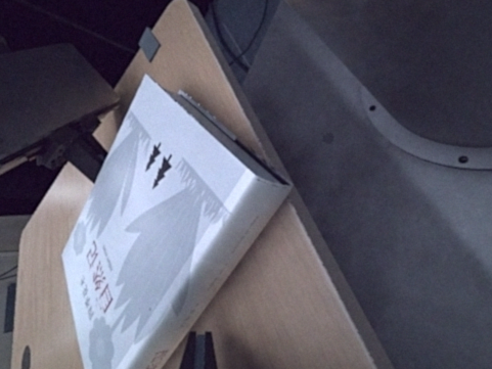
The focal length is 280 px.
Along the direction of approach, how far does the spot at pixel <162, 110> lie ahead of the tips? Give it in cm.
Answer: 1.8 centimeters
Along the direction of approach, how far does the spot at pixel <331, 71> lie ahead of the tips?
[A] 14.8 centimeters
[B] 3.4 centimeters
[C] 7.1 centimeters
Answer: [A] 14.8 centimeters
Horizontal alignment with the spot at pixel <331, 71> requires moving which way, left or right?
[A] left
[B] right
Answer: [B] right
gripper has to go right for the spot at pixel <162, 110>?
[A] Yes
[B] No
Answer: [B] No
